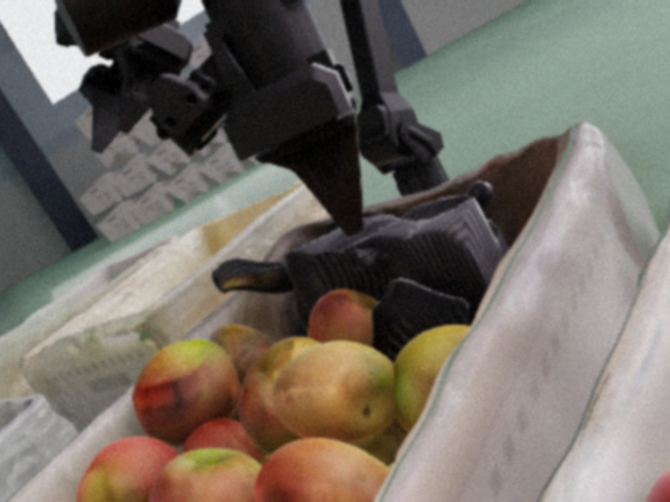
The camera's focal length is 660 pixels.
Query: What's the distance from my viewpoint to the point at (389,364)? Measure in centimeters. A rough figure will do. Format: JSON
Result: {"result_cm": 39}
Query: What's the distance from my viewpoint to the point at (231,391)? Measure in centimeters. A rough figure will do. Format: JSON
Result: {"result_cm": 52}
Query: What's the distance from my viewpoint to the point at (322,407)? Measure in centimeters. A rough figure will do. Format: JSON
Result: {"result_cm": 37}
Query: What's the distance from my viewpoint to the point at (349,168)? Measure in centimeters. A rough figure will do. Format: JSON
Result: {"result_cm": 38}
